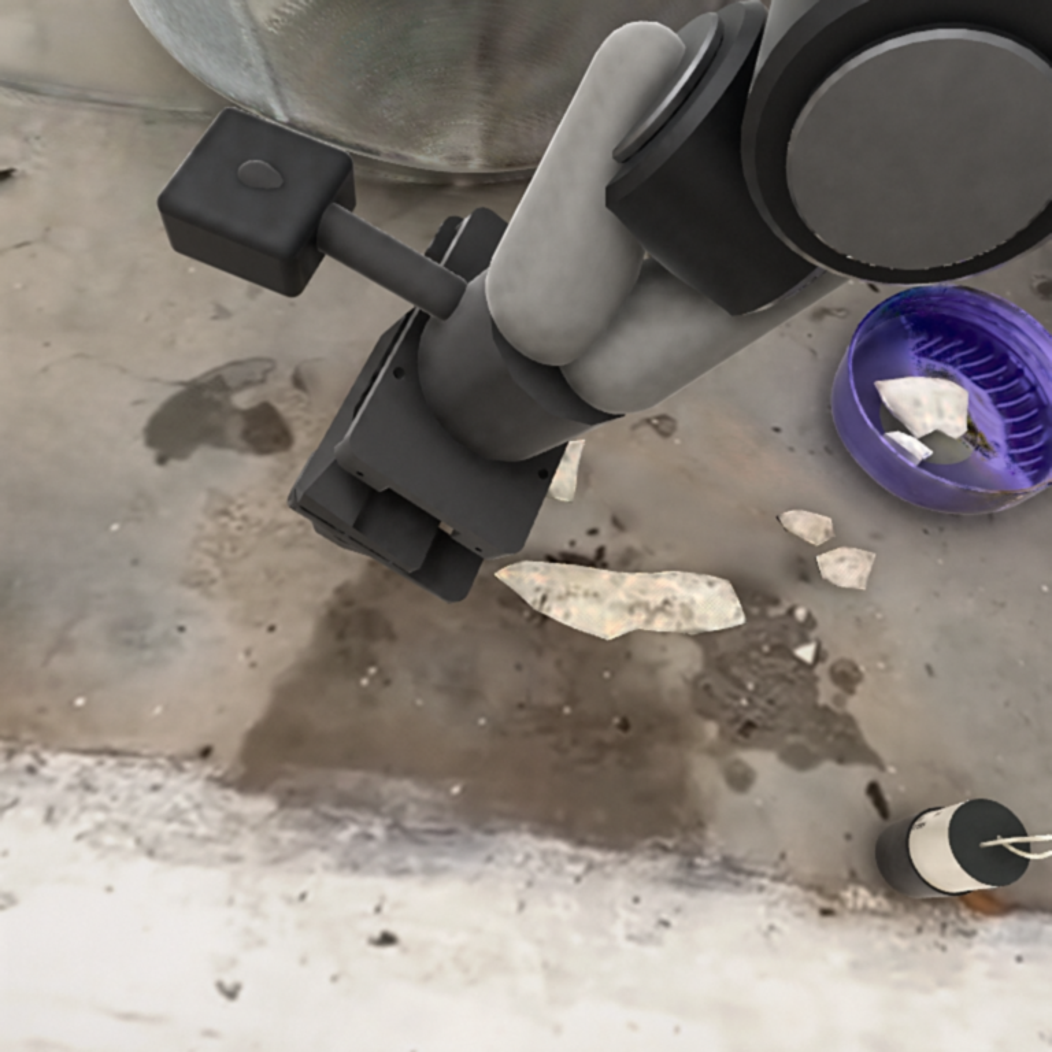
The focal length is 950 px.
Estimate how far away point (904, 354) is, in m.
0.451
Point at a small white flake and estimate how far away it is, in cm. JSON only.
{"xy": [800, 519], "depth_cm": 41.1}
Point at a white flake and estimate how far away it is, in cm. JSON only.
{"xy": [836, 563], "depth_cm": 40.3}
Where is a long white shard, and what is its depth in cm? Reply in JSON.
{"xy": [649, 608], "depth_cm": 38.7}
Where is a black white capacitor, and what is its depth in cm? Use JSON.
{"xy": [943, 848], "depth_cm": 30.8}
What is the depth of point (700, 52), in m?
0.208
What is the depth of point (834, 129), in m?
0.164
